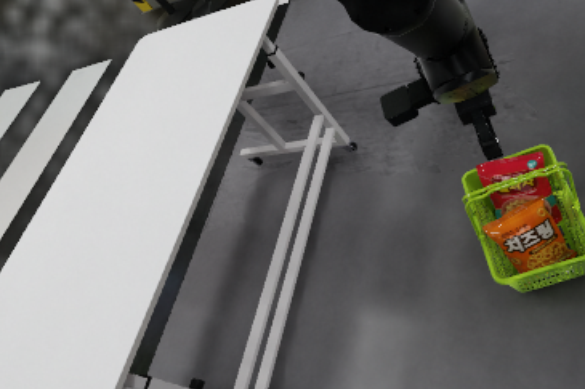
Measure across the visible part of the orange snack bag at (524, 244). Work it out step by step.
Real span ≈ 14.6 cm
Edges: (506, 255), (556, 225)
Span in the image = √((556 - 506)² + (255 - 225)²) = 58 px
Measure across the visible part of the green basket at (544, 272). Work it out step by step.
Real span ≈ 25.1 cm
Edges: (480, 240), (578, 202)
Span in the image = √((578 - 480)² + (240 - 202)²) = 105 px
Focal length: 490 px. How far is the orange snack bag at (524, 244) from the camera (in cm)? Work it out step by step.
Depth = focal length · real span / span in the image = 490 · 14.6 / 58 = 123.3 cm
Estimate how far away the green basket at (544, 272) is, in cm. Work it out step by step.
Depth = focal length · real span / span in the image = 490 · 25.1 / 105 = 117.1 cm
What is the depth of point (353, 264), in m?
1.596
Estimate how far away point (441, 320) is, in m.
1.365
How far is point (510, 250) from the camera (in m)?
1.257
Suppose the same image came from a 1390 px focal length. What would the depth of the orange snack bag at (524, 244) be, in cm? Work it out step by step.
Depth = focal length · real span / span in the image = 1390 · 14.6 / 58 = 349.9 cm
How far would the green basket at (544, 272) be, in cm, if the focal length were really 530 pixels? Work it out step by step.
Depth = focal length · real span / span in the image = 530 · 25.1 / 105 = 126.7 cm
